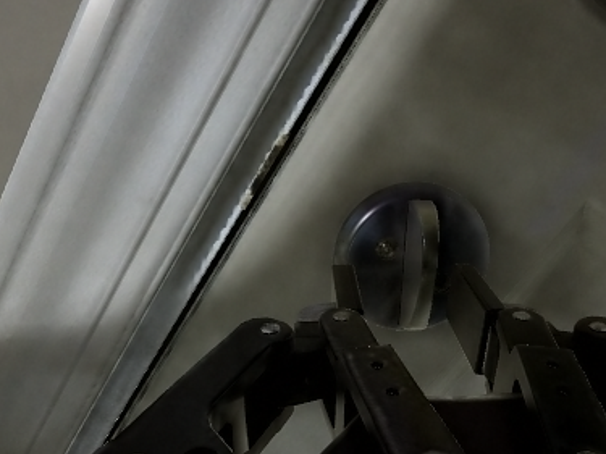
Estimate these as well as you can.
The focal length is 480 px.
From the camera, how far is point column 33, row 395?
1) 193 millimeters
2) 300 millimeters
1

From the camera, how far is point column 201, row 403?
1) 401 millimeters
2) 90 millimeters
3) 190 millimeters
2

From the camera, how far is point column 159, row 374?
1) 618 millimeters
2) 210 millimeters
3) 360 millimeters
2

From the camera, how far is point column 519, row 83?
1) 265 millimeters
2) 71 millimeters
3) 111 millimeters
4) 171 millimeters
4

